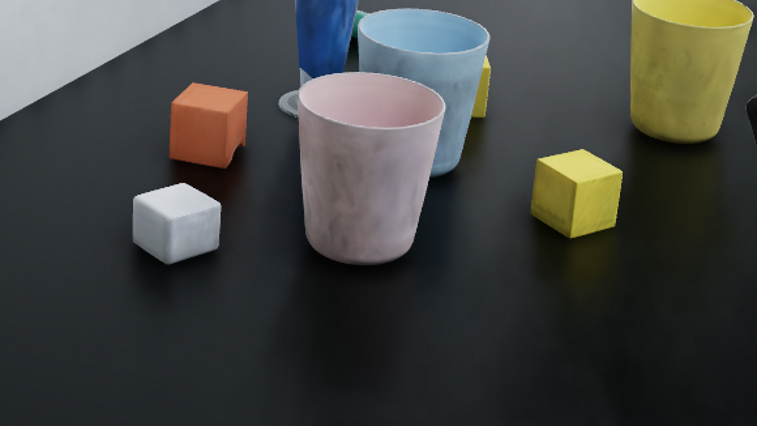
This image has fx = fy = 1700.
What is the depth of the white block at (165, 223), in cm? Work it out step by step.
True size ~ 4.5 cm
Endpoints: (133, 223), (220, 223)
Apparent size = 220 - 133 = 87 px
Distance = focal length * true size / apparent size = 1700 * 4.5 / 87 = 87.9 cm
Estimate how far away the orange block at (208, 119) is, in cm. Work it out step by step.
True size ~ 4.8 cm
Endpoints: (201, 164), (214, 86)
Apparent size = sqrt((214 - 201)**2 + (164 - 86)**2) = 79 px
Distance = focal length * true size / apparent size = 1700 * 4.8 / 79 = 103.3 cm
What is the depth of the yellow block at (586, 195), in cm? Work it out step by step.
True size ~ 4.7 cm
Endpoints: (534, 188), (618, 200)
Apparent size = sqrt((618 - 534)**2 + (200 - 188)**2) = 85 px
Distance = focal length * true size / apparent size = 1700 * 4.7 / 85 = 94.0 cm
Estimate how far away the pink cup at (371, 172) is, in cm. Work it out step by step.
True size ~ 10.4 cm
Endpoints: (371, 73), (371, 265)
Apparent size = 265 - 73 = 192 px
Distance = focal length * true size / apparent size = 1700 * 10.4 / 192 = 92.1 cm
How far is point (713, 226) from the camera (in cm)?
96.1
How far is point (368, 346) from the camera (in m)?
0.80
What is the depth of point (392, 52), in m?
0.95
